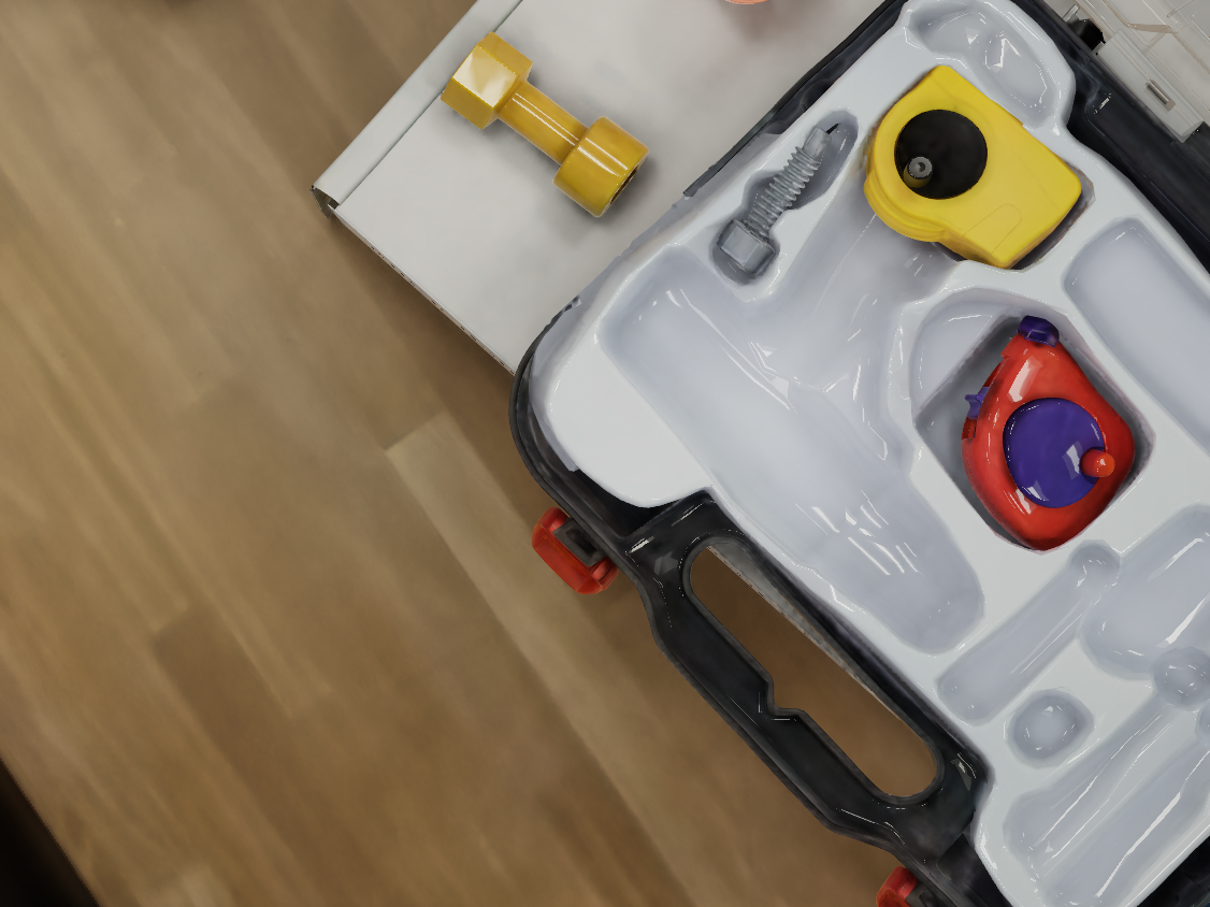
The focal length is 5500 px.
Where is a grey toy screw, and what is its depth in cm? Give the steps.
Position in the image: (752, 249)
Endpoints: (735, 262), (823, 130)
Size in pixels = √((823 - 735)² + (262 - 130)²) = 159 px
Actual size ≈ 5.2 cm
Distance from the camera = focal length · actual size / size in pixels = 5500 · 5.2 / 159 = 179.9 cm
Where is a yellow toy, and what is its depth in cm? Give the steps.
Position in the image: (942, 187)
Endpoints: (883, 119), (1042, 240)
Size in pixels = √((1042 - 883)² + (240 - 119)²) = 200 px
Actual size ≈ 6.5 cm
Distance from the camera = focal length · actual size / size in pixels = 5500 · 6.5 / 200 = 178.8 cm
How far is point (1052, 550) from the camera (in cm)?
178.7
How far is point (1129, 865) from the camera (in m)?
1.79
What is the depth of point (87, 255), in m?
1.96
